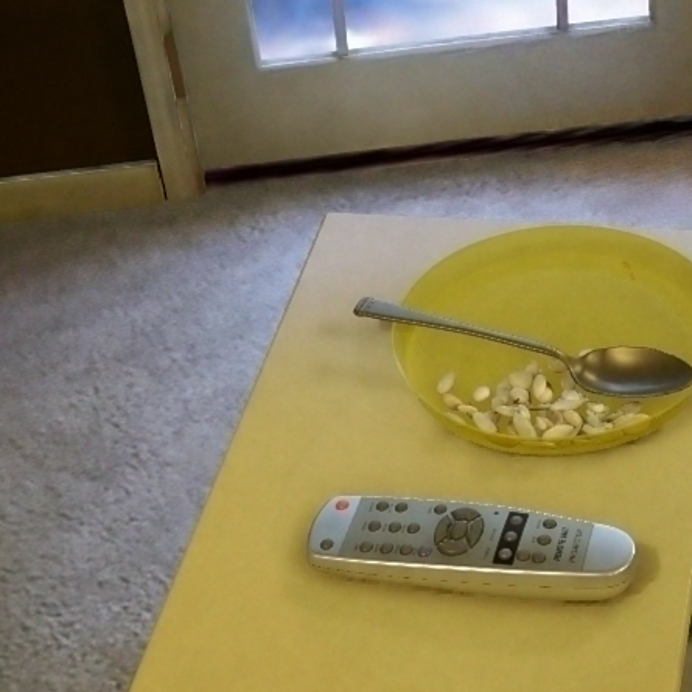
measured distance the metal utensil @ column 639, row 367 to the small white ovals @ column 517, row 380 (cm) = 6.7
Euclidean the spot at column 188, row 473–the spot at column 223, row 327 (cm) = 31.9
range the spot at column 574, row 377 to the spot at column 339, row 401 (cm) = 13.1
